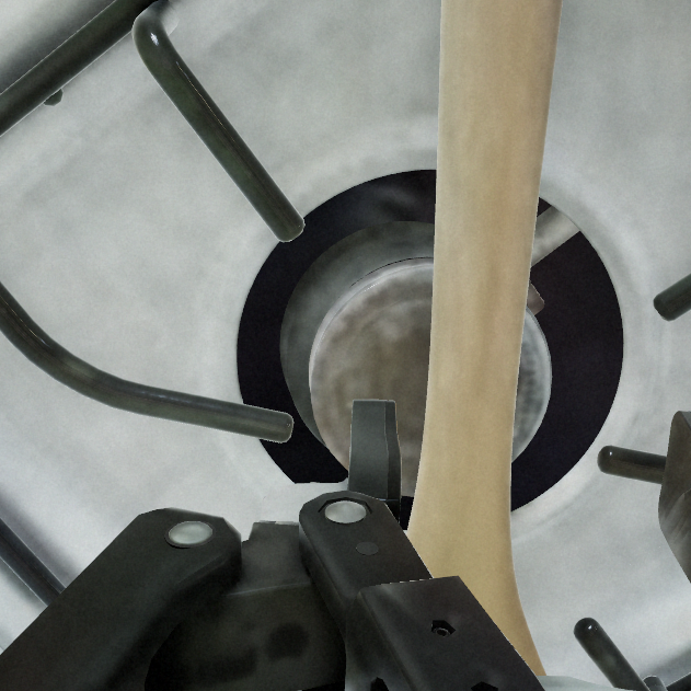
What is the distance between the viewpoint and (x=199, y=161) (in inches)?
9.82

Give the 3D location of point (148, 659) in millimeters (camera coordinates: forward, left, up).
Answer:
(101, 20, -32)

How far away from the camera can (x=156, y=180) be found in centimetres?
25.1

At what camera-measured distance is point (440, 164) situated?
18.6cm

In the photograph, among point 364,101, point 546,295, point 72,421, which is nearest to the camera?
point 364,101

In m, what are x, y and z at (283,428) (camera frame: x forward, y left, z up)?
(0.215, 0.013, -0.018)

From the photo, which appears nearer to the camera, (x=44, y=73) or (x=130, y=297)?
(x=44, y=73)

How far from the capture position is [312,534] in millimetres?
117

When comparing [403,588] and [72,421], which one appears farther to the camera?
[72,421]

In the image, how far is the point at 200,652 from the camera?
11.5cm

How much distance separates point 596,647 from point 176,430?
0.121 m

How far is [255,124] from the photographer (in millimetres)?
246

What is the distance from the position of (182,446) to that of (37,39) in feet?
0.364

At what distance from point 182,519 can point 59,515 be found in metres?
0.164

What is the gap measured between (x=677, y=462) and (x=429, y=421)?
0.181ft

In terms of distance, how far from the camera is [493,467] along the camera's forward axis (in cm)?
20.3

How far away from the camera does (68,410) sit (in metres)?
0.271
